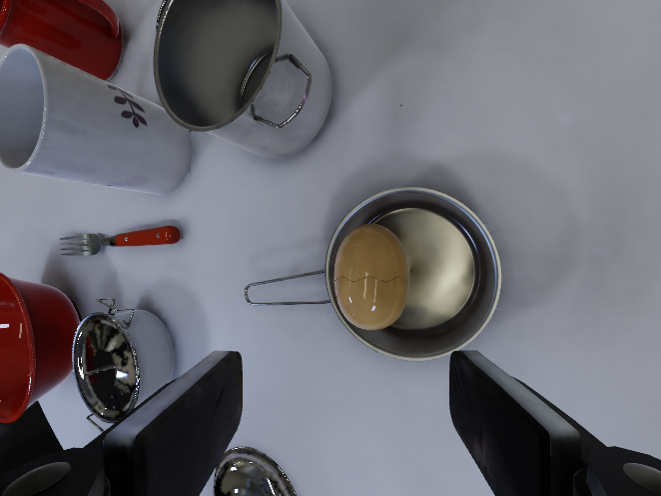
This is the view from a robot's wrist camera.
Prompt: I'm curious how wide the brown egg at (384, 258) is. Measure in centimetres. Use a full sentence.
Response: A gripper closing on the brown egg at (384, 258) needs an opening of about 3.9 cm.

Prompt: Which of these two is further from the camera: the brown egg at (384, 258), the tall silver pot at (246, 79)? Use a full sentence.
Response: Comparing the brown egg at (384, 258) with the tall silver pot at (246, 79), the object at greater depth is the tall silver pot.

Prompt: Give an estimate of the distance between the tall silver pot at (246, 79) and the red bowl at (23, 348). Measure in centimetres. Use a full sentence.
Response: The distance separating the tall silver pot at (246, 79) and the red bowl at (23, 348) is roughly 44.5 cm.

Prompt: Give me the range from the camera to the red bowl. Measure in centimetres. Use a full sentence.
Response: Looking through the camera, the red bowl is about 34.7 cm away.

